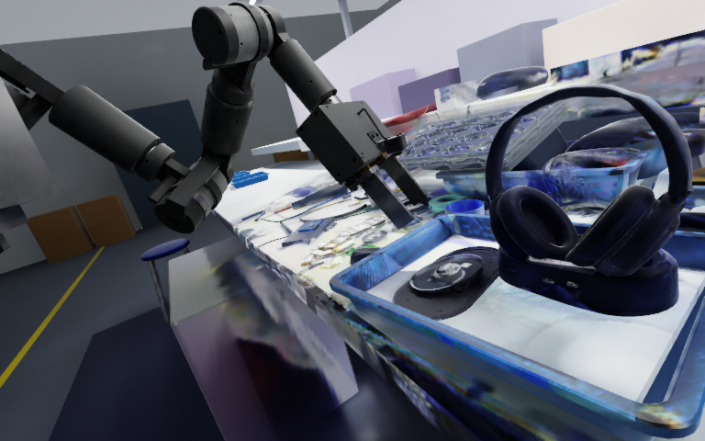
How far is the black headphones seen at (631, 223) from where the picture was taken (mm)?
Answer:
About 277 mm.
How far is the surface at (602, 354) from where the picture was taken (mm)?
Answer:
About 265 mm.
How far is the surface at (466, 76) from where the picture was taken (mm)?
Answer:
About 1304 mm.
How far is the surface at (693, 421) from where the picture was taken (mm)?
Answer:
About 174 mm.
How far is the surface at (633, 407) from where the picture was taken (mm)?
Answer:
About 187 mm.
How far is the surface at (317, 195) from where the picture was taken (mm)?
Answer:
About 1110 mm.
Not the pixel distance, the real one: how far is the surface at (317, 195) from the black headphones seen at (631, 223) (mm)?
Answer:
About 909 mm.
